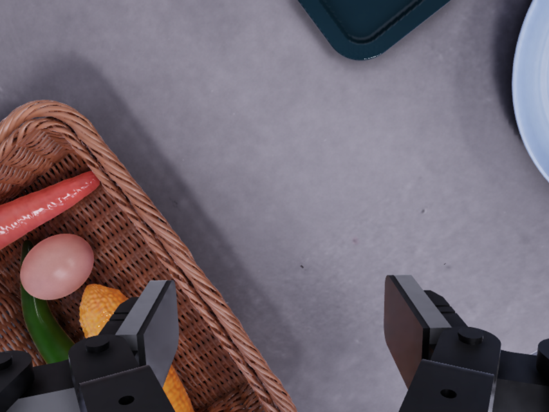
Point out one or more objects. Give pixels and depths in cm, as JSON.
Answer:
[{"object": "pinkish brown egg", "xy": [56, 271], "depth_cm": 34.9}]

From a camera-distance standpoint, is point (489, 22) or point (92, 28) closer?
point (489, 22)

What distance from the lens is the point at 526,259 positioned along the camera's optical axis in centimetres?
35.4

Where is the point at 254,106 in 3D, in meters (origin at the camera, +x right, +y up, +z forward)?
(-0.014, 0.069, 0.354)

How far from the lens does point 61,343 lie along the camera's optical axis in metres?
0.392

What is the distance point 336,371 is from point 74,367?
326mm

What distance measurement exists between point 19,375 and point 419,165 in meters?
0.297

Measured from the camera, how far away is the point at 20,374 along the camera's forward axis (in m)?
0.099

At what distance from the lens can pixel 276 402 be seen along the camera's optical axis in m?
0.337

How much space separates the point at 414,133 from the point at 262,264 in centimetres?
14.5

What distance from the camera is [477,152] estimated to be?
1.116ft

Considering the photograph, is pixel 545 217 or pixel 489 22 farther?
pixel 545 217

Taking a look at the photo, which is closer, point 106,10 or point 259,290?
point 106,10

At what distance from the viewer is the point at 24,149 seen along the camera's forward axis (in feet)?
1.120

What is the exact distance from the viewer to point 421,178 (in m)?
0.350

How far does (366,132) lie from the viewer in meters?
0.348

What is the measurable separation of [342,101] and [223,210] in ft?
0.384

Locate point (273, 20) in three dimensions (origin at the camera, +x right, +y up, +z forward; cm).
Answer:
(-0.1, 12.3, 33.8)
